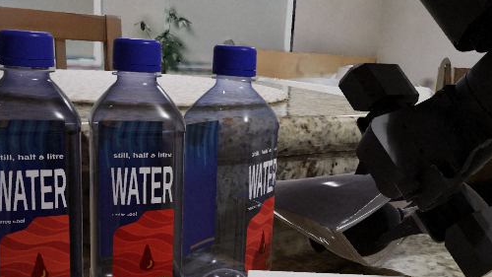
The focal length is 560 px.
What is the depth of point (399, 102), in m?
0.44
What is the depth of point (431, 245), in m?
0.55
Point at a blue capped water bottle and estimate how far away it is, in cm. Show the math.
Pixel: (136, 259)
Edges: (89, 189), (182, 188)
Span in pixels = √((182 - 89)² + (189 - 188)²) = 93 px
Real span ≈ 6.0 cm
Depth = focal length · real span / span in pixels = 560 · 6.0 / 93 = 36.1 cm
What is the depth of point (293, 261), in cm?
48.4
